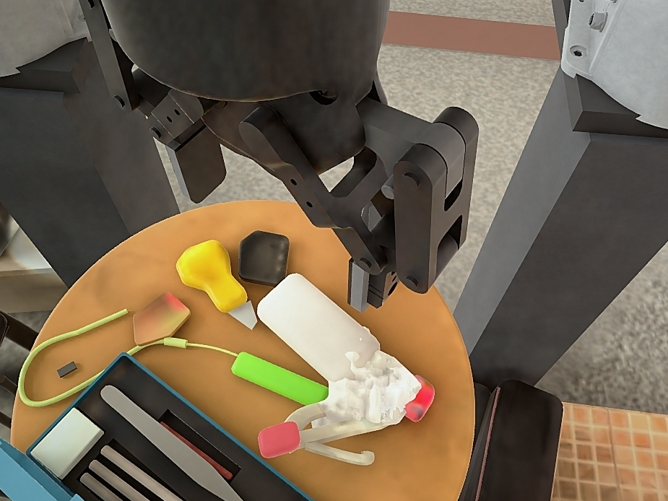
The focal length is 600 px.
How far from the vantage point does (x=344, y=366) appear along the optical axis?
39.3 cm

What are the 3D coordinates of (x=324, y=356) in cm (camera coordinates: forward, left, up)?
(39.6, 0.6, -7.0)

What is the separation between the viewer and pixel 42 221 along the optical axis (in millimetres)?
734

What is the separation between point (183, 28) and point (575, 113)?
48.1cm

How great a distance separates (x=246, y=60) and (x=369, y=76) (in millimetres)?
39

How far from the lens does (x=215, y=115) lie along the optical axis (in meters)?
0.198

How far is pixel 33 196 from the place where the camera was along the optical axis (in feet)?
2.257

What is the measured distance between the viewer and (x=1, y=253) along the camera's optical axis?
111.3 centimetres

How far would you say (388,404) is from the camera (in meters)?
0.385

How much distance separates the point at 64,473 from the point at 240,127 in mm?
284

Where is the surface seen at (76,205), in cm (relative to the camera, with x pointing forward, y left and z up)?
(69.5, 29.8, 5.2)

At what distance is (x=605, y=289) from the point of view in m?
0.753

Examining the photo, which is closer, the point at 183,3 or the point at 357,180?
the point at 183,3

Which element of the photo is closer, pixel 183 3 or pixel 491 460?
pixel 183 3

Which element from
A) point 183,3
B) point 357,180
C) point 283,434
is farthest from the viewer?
point 283,434

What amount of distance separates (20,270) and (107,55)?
1022 millimetres

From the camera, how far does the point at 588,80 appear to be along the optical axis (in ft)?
1.754
